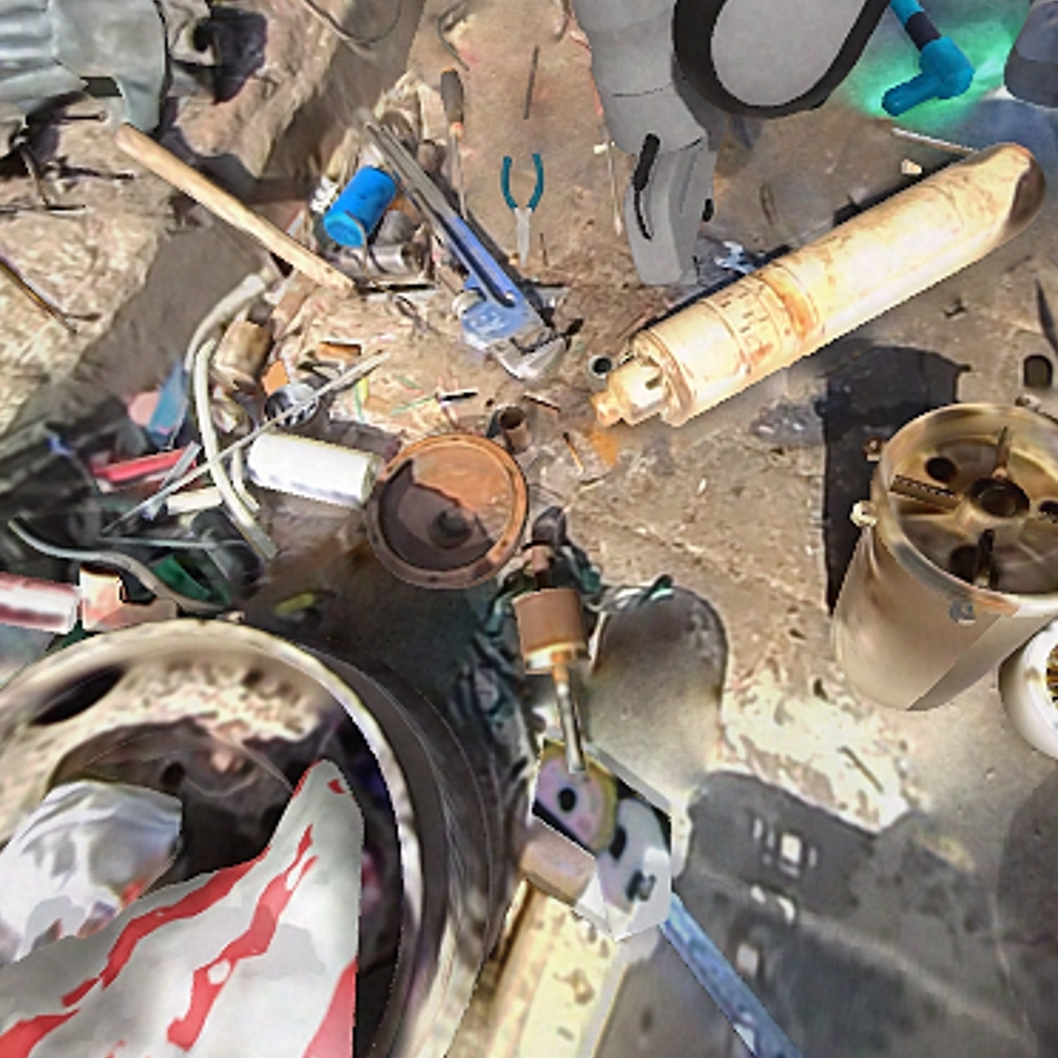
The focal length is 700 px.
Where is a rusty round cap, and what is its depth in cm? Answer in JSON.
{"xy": [436, 504], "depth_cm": 69.6}
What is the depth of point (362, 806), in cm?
49.7
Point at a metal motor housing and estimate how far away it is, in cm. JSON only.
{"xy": [1013, 527], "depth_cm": 41.6}
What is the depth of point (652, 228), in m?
0.498
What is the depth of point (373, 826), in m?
0.491
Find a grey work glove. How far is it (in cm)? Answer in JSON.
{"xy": [46, 21], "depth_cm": 65.9}
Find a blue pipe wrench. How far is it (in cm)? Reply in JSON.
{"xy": [496, 322], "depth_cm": 76.9}
